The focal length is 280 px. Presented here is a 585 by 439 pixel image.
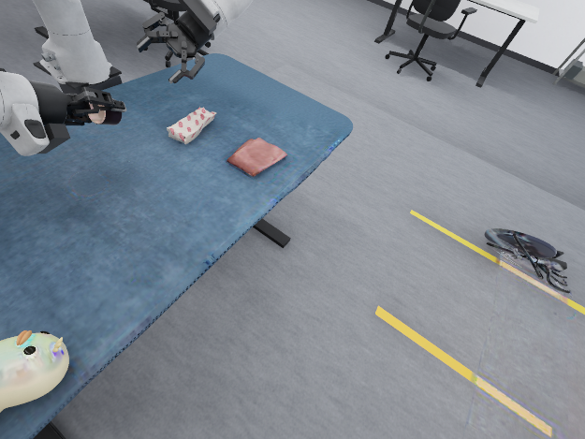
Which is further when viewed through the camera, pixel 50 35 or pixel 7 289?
pixel 50 35

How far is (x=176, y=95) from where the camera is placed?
0.979 meters

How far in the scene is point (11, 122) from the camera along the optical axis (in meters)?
0.454

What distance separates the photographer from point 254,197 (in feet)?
2.479

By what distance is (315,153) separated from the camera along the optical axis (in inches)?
36.15

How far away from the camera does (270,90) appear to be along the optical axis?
3.633 feet

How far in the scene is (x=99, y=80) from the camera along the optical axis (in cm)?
94.1

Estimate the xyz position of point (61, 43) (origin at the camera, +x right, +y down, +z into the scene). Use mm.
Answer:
(-693, -526, 837)

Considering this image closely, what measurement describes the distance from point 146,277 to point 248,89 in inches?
32.01

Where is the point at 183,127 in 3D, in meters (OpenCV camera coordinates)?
(-0.327, -0.274, 0.838)

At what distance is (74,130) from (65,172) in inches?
6.72

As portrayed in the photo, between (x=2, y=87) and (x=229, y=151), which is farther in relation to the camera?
(x=229, y=151)

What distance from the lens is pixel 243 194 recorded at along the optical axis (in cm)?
75.7

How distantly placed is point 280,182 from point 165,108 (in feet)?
1.575

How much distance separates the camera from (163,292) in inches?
22.18

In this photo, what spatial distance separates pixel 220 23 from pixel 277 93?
1.405 ft

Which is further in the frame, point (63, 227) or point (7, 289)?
point (63, 227)
